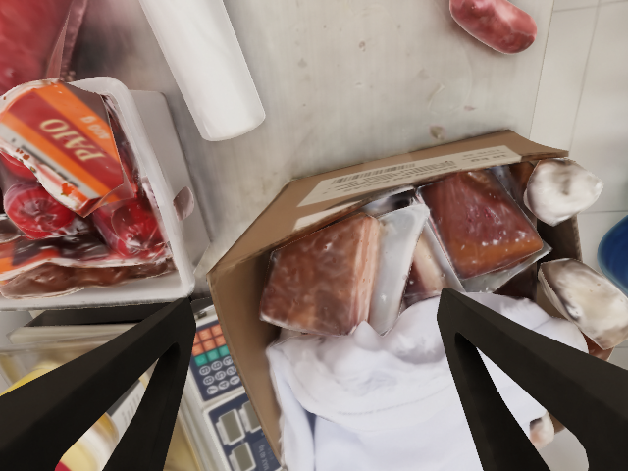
### What's the distance from my viewpoint to the surface at [60, 188] in inches? A rough figure will do.
approx. 8 inches

### What's the distance from my viewpoint to the sausage pack seen at [75, 130] in inches? A rough figure will do.
approx. 9 inches

### What's the distance from my viewpoint to the surface at [138, 381] in inches? A rough figure will do.
approx. 16 inches

### What's the distance from my viewpoint to the surface at [574, 321] in inches? A rough figure will do.
approx. 9 inches

### In the tool frame, what's the up/down move from the current aim to the sausage pack seen at [75, 130] in inches? A rough figure will do.
1 inch up

### Relative to my gripper, is the surface at [574, 321] on the left or the right?
right

